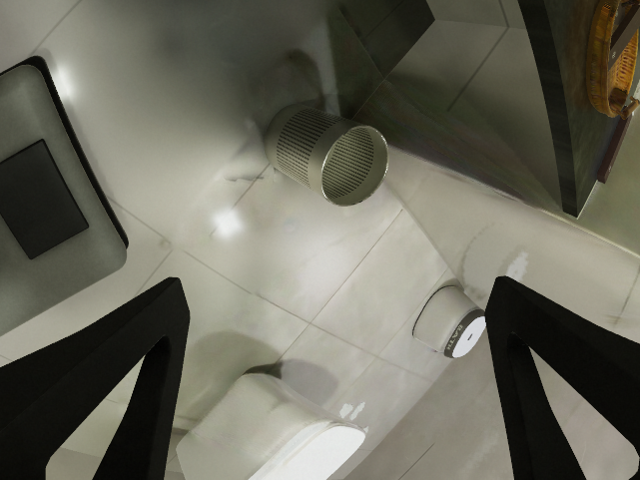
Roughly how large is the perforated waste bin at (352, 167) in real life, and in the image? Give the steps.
Actual span ≈ 34.0 cm
Edge pixels: (264, 137), (385, 175)
Span in pixels = sqrt((385 - 264)^2 + (175 - 137)^2) = 127 px
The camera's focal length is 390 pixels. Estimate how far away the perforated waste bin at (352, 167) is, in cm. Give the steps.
Depth = focal length * actual span / span in pixels = 390 * 34.0 / 127 = 104.4 cm
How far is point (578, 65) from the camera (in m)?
0.446
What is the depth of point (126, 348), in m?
0.062
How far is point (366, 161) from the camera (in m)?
1.013
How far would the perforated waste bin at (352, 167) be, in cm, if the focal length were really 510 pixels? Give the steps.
Depth = focal length * actual span / span in pixels = 510 * 34.0 / 127 = 136.5 cm
